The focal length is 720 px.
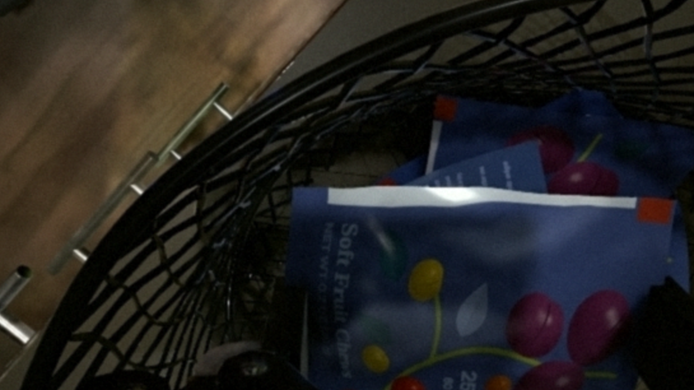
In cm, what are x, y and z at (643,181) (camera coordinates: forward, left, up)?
(17.8, -7.4, 0.3)

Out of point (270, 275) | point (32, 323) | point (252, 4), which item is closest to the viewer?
point (270, 275)

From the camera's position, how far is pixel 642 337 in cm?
15.5

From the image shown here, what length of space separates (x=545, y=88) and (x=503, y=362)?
3.07 inches

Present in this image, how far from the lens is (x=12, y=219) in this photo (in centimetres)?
116.8

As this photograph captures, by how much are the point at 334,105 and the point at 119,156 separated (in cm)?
109.8

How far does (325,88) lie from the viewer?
0.088 m

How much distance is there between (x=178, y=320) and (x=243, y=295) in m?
0.062

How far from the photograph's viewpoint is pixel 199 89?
1.110m

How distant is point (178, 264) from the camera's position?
212 millimetres

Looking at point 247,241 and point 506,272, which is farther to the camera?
point 247,241

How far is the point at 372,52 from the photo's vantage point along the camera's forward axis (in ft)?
0.285

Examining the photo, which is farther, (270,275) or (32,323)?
(32,323)

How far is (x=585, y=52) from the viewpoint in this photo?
195mm

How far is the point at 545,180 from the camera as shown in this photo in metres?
0.181

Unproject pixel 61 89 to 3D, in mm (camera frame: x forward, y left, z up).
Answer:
(1108, 435, 160)

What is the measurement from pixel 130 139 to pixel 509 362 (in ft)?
3.459

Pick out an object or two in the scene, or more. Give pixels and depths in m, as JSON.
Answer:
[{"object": "waste basket", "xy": [78, 309], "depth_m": 0.096}, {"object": "drawer handle", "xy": [98, 219], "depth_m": 0.569}]
